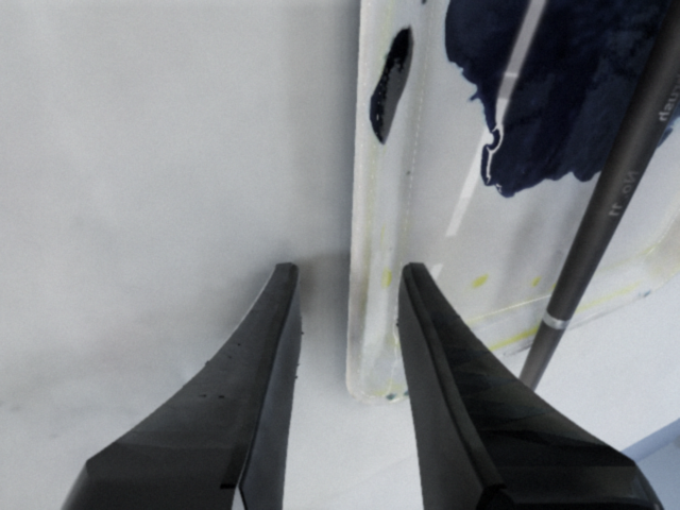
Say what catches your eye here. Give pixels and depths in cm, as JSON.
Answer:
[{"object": "dark paint brush", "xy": [618, 186], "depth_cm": 13.1}]

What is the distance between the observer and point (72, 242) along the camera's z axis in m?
0.09

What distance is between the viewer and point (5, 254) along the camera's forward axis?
8.4 cm

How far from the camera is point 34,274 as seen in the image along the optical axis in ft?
0.29

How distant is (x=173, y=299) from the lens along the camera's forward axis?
0.351 ft

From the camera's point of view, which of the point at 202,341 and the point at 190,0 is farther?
the point at 202,341

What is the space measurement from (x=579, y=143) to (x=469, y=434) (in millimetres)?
114

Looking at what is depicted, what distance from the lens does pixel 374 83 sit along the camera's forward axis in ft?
0.28

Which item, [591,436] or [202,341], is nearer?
[591,436]

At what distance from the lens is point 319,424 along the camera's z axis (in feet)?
0.56

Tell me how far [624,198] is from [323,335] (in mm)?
103

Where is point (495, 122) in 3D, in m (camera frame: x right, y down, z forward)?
(0.042, -0.036, 0.118)

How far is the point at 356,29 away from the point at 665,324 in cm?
31.6

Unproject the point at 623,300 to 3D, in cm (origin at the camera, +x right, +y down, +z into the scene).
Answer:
(13.6, 2.2, 20.8)

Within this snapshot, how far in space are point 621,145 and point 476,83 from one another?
0.172 ft

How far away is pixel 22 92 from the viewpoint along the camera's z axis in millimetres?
71

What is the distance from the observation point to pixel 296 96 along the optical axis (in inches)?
3.63
